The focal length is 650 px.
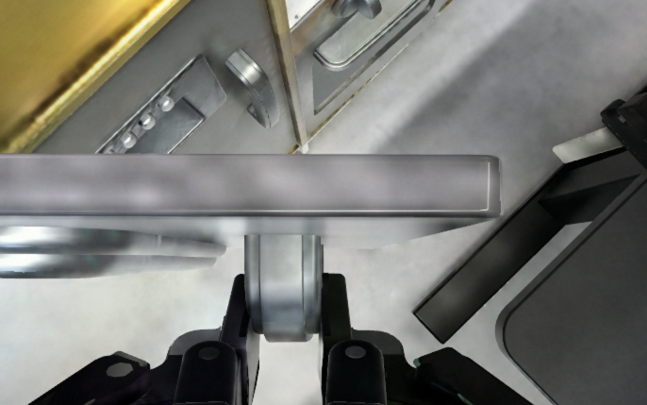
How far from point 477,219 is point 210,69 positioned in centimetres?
40.3

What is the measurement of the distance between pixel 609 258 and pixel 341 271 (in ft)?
2.36

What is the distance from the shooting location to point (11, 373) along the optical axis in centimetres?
106.4

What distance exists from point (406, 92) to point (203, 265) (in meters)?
0.89

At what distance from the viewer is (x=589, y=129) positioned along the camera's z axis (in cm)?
109.9

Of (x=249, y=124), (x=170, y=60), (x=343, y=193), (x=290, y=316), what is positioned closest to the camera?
(x=343, y=193)

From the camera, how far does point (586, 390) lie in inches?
14.57

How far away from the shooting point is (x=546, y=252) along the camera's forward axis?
42.57 inches

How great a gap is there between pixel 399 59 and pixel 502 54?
0.575ft

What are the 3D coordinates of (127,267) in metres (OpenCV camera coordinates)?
(-0.047, 0.016, 0.154)

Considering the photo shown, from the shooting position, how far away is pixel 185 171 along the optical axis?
0.09 metres

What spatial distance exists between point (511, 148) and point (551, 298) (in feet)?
2.49

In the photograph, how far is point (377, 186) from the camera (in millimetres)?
91

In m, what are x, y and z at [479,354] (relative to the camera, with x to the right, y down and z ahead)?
(0.255, 0.248, 1.067)

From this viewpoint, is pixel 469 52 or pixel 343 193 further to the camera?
pixel 469 52

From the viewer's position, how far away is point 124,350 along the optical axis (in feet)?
3.50

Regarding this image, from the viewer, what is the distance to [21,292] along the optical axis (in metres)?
1.07

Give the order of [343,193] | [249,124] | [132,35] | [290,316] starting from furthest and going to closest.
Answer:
[249,124], [132,35], [290,316], [343,193]

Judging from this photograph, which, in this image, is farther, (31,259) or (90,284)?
(90,284)

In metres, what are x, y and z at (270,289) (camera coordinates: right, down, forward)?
(-0.013, 0.021, 0.156)

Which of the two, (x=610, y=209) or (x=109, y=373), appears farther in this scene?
(x=610, y=209)

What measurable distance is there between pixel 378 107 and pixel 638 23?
46.7 cm

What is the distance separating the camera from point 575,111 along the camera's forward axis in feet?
3.61
